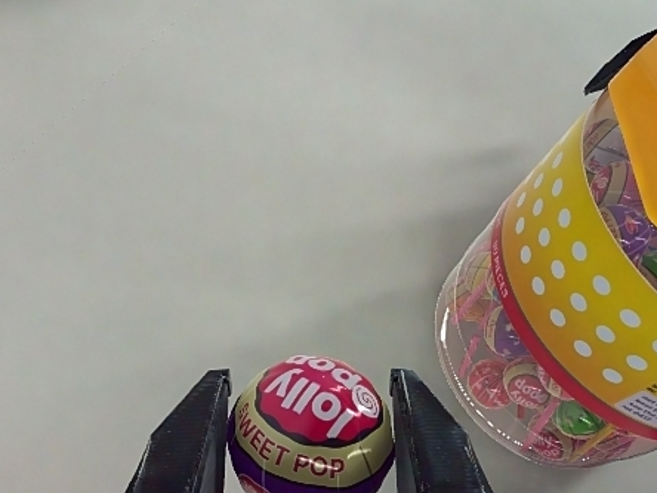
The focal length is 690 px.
camera to the spot at pixel column 589, row 287 distance pls
(Unit: inches)
Answer: 10 inches.
camera to the purple lollipop @ column 286, row 440 distance pls
(Unit: inches)
Answer: 4 inches.
camera to the spot at pixel column 222, row 452 distance pls
(Unit: inches)
Answer: 4 inches.
